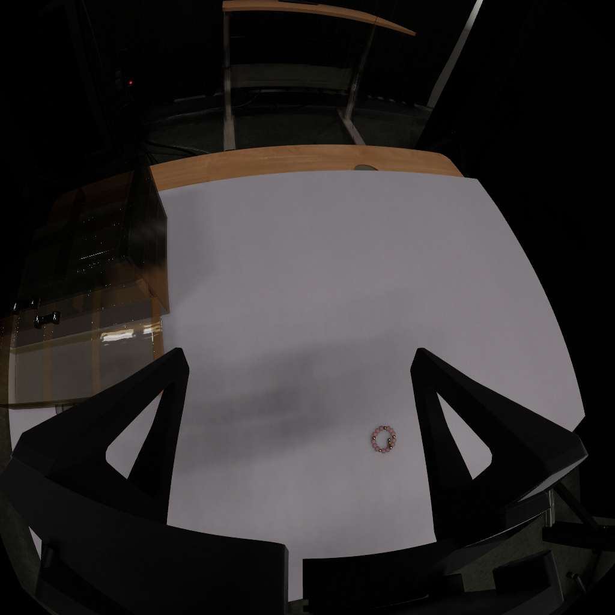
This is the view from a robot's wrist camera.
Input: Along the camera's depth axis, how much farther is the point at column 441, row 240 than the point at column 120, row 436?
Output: 154 mm
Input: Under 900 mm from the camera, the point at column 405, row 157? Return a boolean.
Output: true
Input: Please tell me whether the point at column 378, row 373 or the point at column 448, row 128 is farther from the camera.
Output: the point at column 448, row 128
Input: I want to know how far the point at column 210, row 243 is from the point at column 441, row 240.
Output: 305 mm
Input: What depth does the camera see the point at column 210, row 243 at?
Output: 292 mm
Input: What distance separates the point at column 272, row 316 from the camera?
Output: 268 mm
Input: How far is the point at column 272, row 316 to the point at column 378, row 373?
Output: 118 mm
